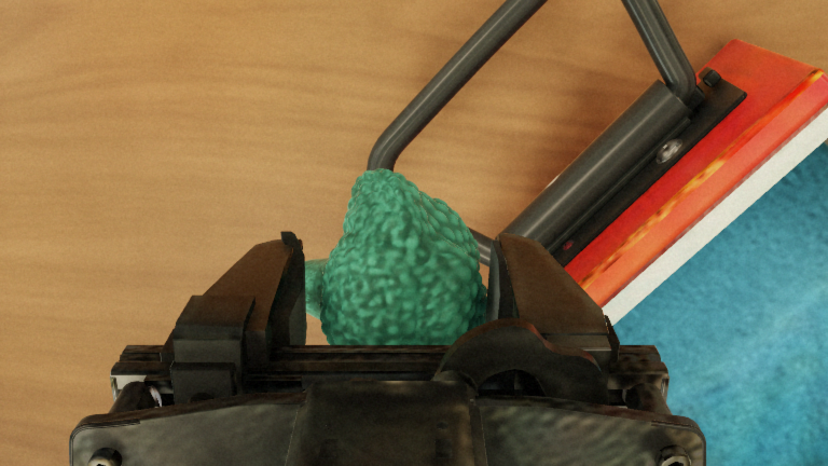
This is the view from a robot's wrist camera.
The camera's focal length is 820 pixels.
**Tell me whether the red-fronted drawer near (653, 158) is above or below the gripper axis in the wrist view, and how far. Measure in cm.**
1.3 cm up

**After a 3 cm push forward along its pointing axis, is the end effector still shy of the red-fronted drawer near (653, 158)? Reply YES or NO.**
YES

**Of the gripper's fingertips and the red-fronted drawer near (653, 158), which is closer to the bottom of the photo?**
the gripper's fingertips

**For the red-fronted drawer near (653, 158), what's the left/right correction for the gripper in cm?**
7.2 cm right

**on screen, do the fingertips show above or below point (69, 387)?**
above

